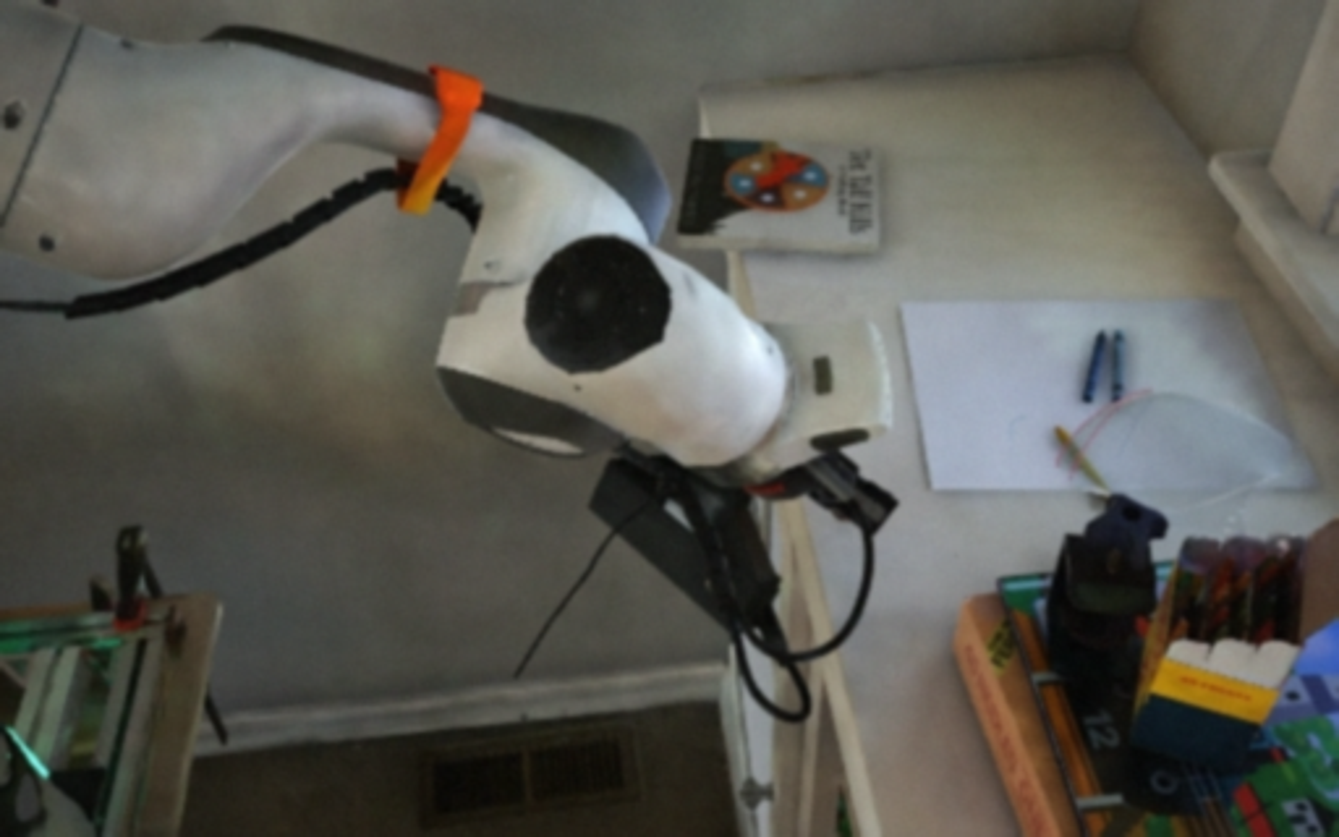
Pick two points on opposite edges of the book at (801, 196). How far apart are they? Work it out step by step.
Actual size ≈ 18.1 cm
Endpoints: (683, 192), (878, 200)
Size in pixels = √((878 - 683)² + (200 - 192)²) = 195 px
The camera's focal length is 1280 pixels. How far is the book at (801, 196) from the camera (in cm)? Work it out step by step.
Depth = focal length × actual size / size in pixels = 1280 × 18.1 / 195 = 118.8 cm
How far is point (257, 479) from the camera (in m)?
1.683
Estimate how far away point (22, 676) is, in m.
1.164
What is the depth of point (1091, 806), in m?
0.687
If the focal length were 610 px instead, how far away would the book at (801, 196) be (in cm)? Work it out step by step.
Depth = focal length × actual size / size in pixels = 610 × 18.1 / 195 = 56.6 cm
